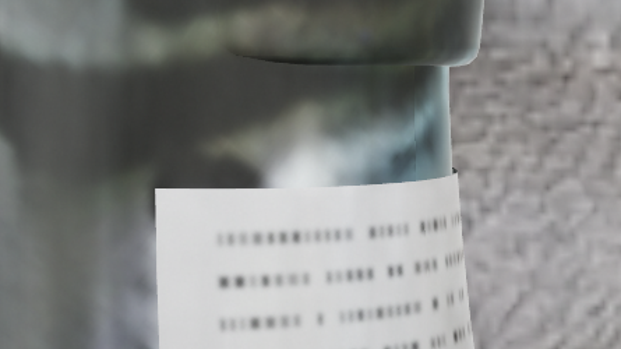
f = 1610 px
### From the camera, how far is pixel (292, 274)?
Depth: 9.2 centimeters.

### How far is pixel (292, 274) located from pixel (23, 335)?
~1.6 centimeters

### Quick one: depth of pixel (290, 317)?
Maybe 9.2 centimeters.

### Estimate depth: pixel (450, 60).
Maybe 9.9 centimeters.

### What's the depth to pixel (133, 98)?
Somewhere near 8.9 centimeters.

